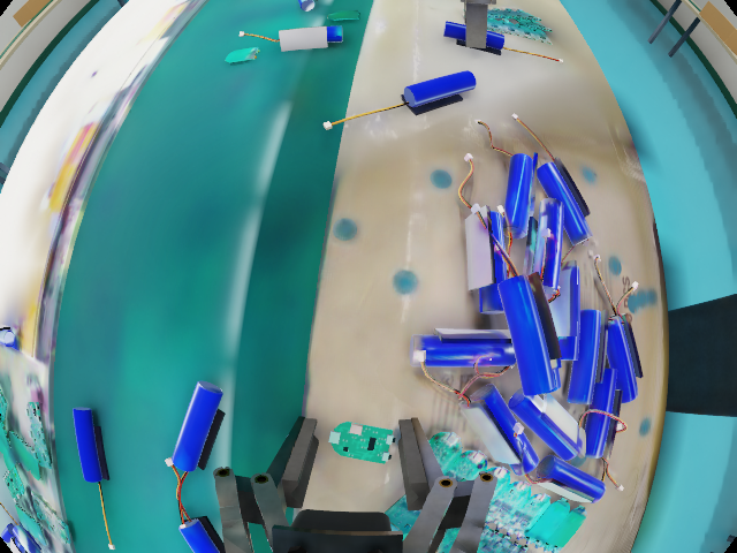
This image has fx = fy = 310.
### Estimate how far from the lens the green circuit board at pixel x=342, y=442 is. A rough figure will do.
18 cm

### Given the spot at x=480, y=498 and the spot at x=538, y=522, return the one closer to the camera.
the spot at x=480, y=498

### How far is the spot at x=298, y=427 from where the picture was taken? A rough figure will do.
16 cm

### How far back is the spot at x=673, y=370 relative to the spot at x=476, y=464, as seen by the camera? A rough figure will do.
11 cm

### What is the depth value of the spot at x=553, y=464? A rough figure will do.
16 cm

